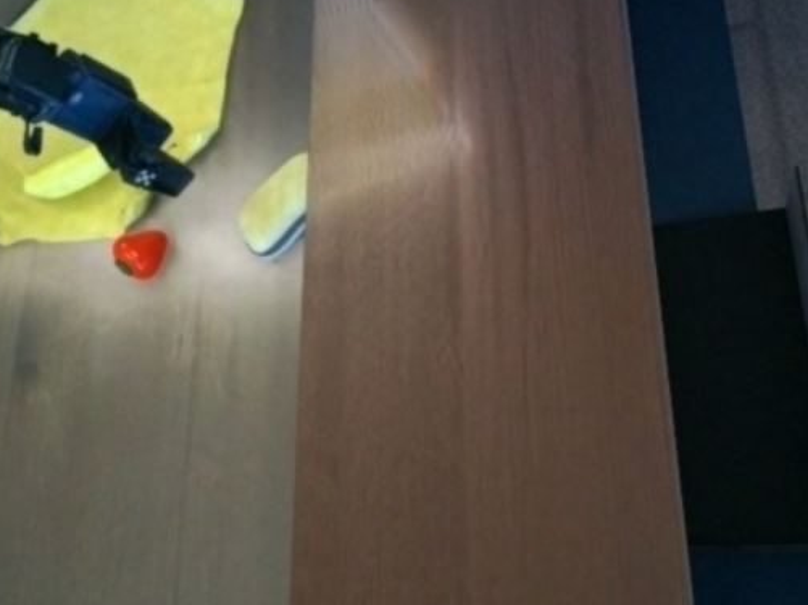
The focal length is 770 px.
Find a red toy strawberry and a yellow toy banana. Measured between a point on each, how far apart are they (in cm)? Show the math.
Red toy strawberry: pixel (141, 257), depth ≈ 63.7 cm
Yellow toy banana: pixel (87, 171), depth ≈ 69.6 cm
Offset across the image ≈ 10.5 cm
Depth offset = 69.6 - 63.7 = 5.9 cm
Straight-line distance = √(offset across the image² + depth offset²) = √(10.5² + 5.9²) = 12.0 cm
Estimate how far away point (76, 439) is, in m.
0.643
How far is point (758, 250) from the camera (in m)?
0.542
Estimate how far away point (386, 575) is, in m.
0.423
